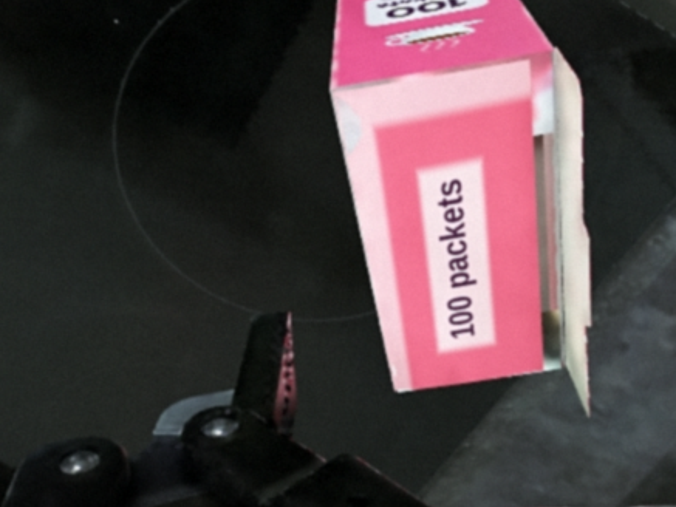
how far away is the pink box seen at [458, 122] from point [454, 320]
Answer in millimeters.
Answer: About 75 mm
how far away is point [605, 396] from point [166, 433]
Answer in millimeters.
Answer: About 435 mm
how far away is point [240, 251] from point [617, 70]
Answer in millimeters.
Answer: About 221 mm
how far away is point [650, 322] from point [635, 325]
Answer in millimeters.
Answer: About 9 mm
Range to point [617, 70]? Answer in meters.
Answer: About 0.385 m
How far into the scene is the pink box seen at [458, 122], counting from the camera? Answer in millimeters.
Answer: About 242 mm
